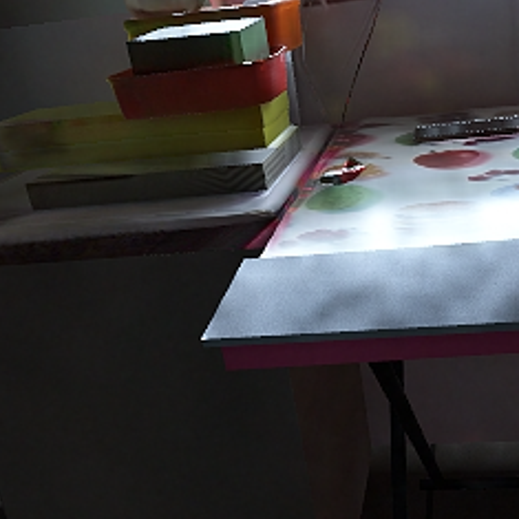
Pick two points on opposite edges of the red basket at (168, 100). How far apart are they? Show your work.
True span ≈ 22.6 cm
Edge pixels: (116, 99), (286, 73)
Span in the image = √((286 - 116)² + (99 - 73)²) = 172 px
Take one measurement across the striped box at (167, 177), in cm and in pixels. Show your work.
True span ≈ 36.1 cm
Edge pixels: (31, 201), (295, 155)
Span in the image = √((295 - 31)² + (201 - 155)²) = 268 px
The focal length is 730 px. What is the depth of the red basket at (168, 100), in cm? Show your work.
Depth = focal length × true span / span in the image = 730 × 22.6 / 172 = 95.9 cm
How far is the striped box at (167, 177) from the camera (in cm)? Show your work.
Depth = focal length × true span / span in the image = 730 × 36.1 / 268 = 98.3 cm
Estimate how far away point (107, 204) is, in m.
0.97
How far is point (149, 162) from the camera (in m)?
1.01
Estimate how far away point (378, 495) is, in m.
1.44
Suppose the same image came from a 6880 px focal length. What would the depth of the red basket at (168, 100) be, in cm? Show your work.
Depth = focal length × true span / span in the image = 6880 × 22.6 / 172 = 904.0 cm
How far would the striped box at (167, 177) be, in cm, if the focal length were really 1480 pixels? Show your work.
Depth = focal length × true span / span in the image = 1480 × 36.1 / 268 = 199.4 cm
